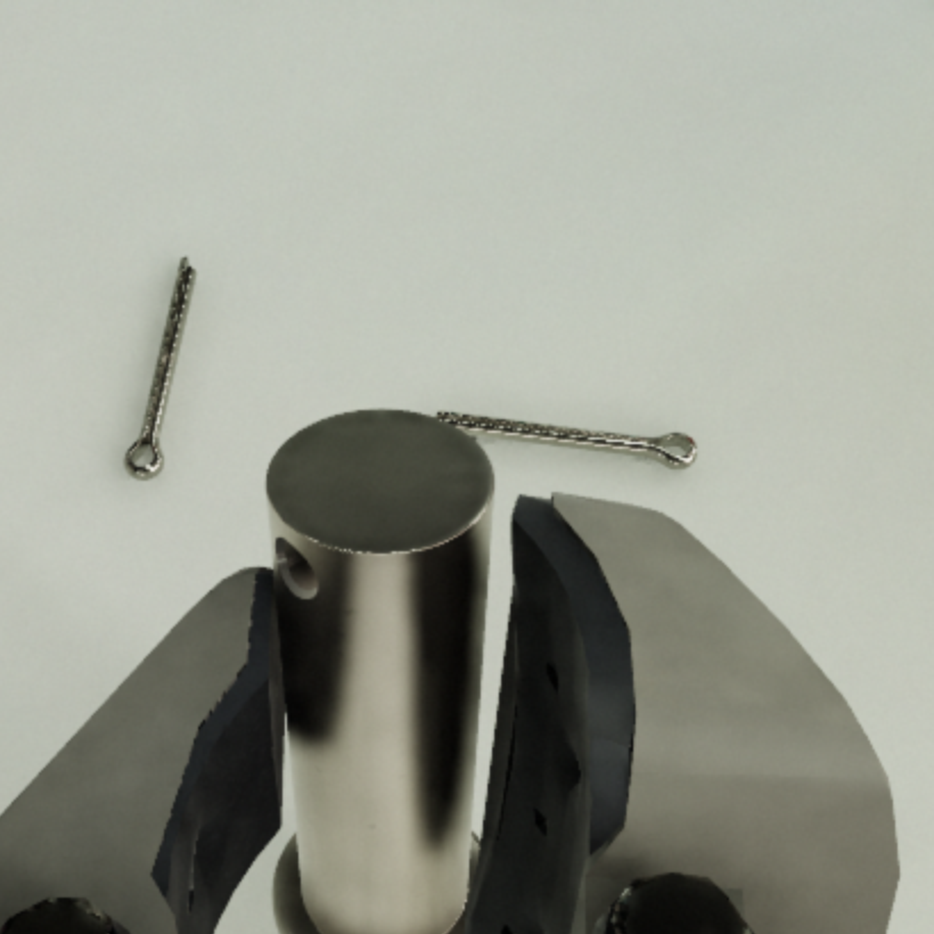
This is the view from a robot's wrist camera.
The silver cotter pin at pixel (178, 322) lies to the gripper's left.
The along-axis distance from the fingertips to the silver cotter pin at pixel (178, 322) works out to 13 centimeters.
